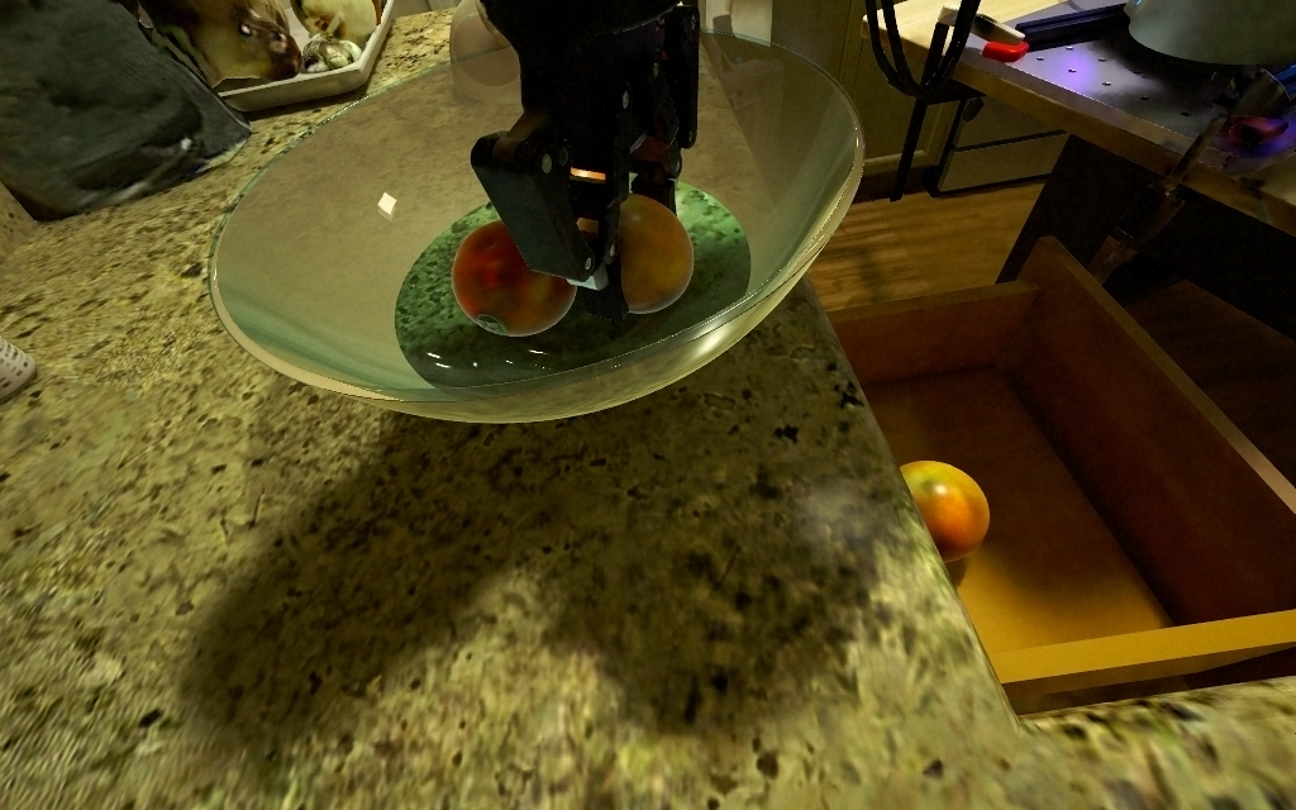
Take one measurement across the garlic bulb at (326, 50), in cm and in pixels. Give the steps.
Physical size ≈ 5.9 cm
Edges: (302, 56), (356, 45)
Size in the image = √((356 - 302)² + (56 - 45)²) = 55 px
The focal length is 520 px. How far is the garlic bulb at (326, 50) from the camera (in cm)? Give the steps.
Depth = focal length × physical size / size in the image = 520 × 5.9 / 55 = 55.8 cm
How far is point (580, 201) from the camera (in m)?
0.220
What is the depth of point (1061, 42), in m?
0.554
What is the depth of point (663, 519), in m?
0.233
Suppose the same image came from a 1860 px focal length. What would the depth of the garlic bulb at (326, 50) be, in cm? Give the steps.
Depth = focal length × physical size / size in the image = 1860 × 5.9 / 55 = 199.5 cm
